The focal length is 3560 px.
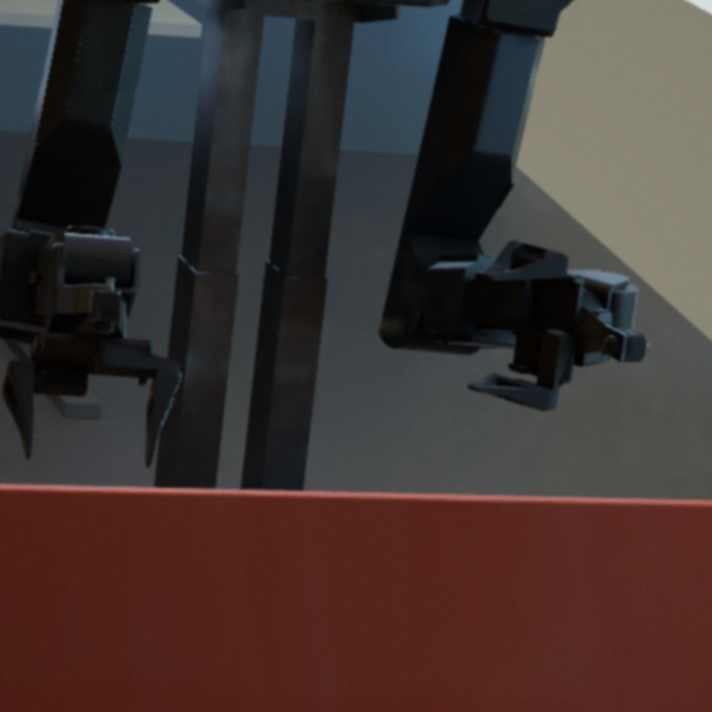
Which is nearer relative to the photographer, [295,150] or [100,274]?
[100,274]

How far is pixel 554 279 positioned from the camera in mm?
3249

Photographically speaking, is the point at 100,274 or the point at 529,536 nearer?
the point at 529,536

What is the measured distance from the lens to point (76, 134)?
3.365 meters

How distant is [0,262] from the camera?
3.278m

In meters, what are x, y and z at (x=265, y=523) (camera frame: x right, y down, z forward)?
(-0.053, 0.098, 2.089)

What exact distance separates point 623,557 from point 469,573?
0.099 metres

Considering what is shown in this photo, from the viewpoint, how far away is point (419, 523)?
2.118 meters

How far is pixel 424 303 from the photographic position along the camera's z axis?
3.538 m

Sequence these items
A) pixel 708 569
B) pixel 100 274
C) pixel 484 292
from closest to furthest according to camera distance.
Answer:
1. pixel 708 569
2. pixel 100 274
3. pixel 484 292

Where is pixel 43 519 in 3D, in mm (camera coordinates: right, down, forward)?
(-180, 94, 2047)

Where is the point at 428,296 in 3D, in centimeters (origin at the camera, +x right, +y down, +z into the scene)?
(7.2, -5.9, 352.9)

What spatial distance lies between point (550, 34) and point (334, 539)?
146.9 cm

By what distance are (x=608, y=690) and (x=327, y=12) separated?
4.904 ft

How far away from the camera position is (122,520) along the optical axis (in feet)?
6.764

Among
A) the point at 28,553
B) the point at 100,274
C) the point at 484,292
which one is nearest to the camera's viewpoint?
the point at 28,553

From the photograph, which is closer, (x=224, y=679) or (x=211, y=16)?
(x=224, y=679)

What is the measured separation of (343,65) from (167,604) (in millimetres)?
1564

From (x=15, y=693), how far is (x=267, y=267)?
5.398 feet

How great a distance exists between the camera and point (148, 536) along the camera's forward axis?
6.788 feet

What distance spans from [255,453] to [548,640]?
1556 millimetres

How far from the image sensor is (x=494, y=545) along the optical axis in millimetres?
2136

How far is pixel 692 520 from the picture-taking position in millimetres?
2171
